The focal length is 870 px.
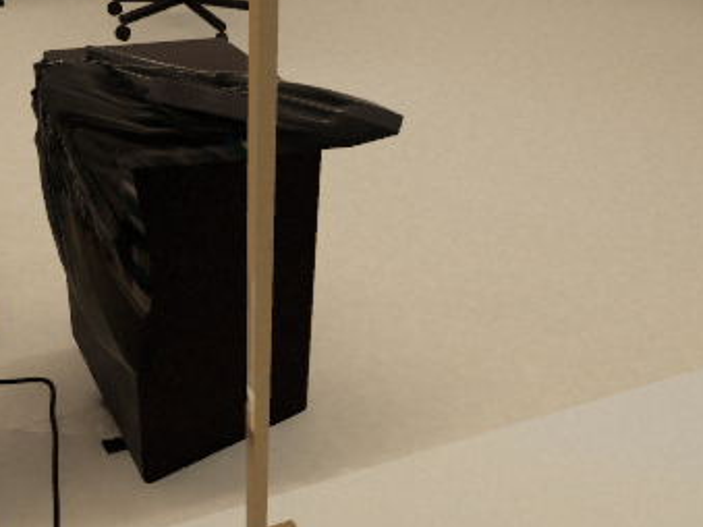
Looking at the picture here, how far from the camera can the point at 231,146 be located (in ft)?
3.379

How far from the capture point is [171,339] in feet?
3.880

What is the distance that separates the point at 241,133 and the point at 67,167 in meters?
0.249

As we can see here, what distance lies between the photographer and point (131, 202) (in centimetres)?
98.2

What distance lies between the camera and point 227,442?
4.429ft

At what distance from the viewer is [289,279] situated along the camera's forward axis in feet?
4.225

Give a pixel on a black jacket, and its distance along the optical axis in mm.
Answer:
(92, 104), 1042 mm

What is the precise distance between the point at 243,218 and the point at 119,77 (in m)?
0.241

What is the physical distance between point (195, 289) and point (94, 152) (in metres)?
0.258

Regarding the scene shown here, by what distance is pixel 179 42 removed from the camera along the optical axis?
142.7 centimetres

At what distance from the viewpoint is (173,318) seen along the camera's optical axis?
1.170 metres

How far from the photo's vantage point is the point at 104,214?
1.007 meters

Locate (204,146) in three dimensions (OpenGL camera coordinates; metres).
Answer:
(-0.175, 0.137, -1.017)

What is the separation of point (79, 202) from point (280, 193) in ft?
0.877

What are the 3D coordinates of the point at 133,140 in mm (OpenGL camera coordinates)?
(-253, 142, -1001)
